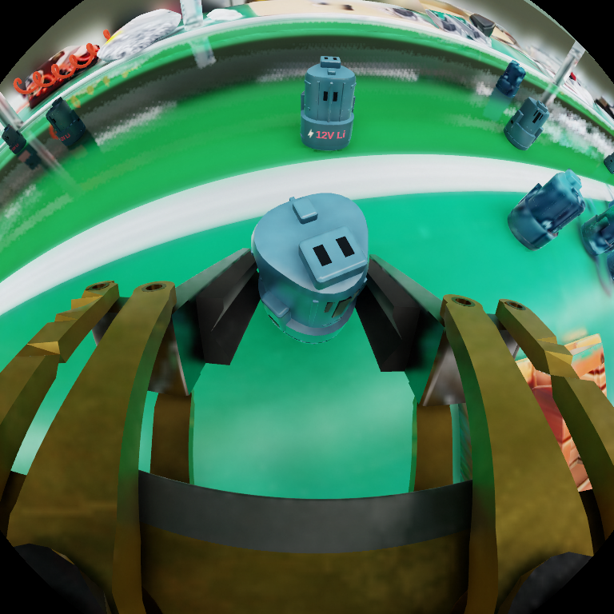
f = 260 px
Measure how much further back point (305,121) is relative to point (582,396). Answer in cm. 15.0cm
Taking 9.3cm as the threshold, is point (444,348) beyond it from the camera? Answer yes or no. No
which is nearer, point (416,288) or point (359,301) Point (416,288)
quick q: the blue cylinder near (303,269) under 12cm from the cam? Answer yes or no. Yes
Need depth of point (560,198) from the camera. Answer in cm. 11.5cm
